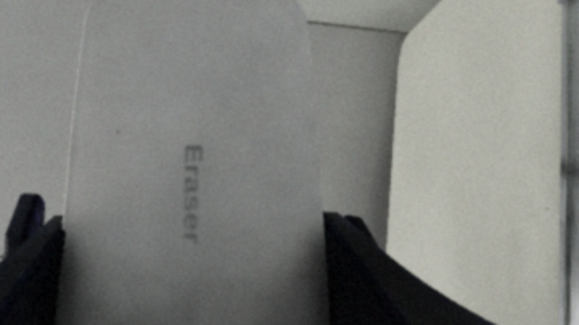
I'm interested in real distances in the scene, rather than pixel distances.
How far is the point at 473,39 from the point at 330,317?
473 mm

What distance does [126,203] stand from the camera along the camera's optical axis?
0.340 ft

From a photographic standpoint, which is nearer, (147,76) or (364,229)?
(147,76)

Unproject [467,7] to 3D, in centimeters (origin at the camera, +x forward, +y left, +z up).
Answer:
(54.4, -17.7, 16.2)

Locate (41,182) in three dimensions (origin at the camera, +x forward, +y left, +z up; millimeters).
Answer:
(663, 372, -30)

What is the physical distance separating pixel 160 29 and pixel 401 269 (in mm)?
81

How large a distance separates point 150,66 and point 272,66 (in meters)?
0.031

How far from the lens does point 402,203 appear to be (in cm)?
63.7

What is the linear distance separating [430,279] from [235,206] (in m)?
0.474

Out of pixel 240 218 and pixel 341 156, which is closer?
pixel 240 218

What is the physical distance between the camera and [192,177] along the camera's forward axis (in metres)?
0.107

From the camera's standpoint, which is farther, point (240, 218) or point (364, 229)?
point (364, 229)

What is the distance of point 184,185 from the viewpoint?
10.7 cm

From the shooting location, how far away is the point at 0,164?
0.651 meters

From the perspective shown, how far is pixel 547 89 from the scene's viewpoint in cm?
40.3

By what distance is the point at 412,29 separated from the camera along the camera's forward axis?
684mm

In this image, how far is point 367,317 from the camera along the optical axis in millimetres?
88
